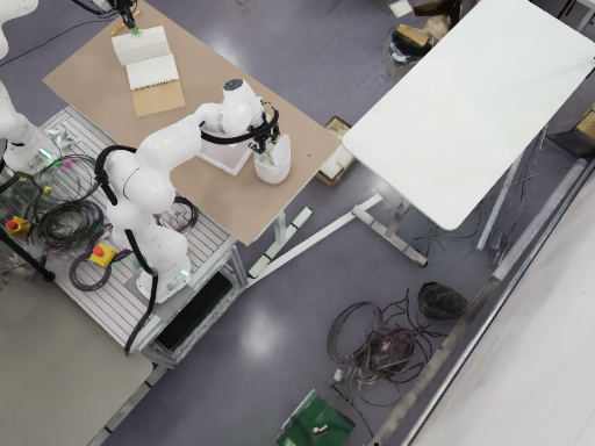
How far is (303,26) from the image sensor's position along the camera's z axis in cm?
340.8

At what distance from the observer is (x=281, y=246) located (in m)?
2.805

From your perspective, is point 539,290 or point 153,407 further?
point 153,407

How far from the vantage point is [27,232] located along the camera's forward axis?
79.79 inches

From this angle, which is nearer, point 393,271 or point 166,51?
point 166,51

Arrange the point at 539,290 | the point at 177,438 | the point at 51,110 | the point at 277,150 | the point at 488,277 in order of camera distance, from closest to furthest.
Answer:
the point at 277,150 → the point at 539,290 → the point at 177,438 → the point at 488,277 → the point at 51,110

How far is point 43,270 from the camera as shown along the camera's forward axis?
6.254 feet

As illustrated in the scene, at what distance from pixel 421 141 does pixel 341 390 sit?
1346 millimetres

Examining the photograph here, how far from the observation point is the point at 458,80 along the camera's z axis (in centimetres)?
217.0

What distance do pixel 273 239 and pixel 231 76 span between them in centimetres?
102.1

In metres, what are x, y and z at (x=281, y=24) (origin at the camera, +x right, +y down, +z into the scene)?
(-0.108, -1.368, 3.410)

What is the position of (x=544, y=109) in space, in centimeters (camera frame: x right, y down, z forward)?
(106.1, -48.7, 212.2)

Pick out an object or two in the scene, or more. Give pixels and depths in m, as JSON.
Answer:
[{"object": "white trash bin", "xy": [280, 152], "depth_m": 1.823}, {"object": "green case", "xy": [331, 430], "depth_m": 2.405}, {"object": "brown spiral notebook", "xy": [152, 91], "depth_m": 2.136}, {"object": "white paper", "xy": [149, 45], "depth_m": 2.018}]

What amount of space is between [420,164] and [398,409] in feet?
4.165

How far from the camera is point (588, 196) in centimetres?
267.9

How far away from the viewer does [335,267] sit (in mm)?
2798

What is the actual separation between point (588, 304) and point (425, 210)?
640 mm

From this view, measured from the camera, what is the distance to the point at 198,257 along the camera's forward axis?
202.5 cm
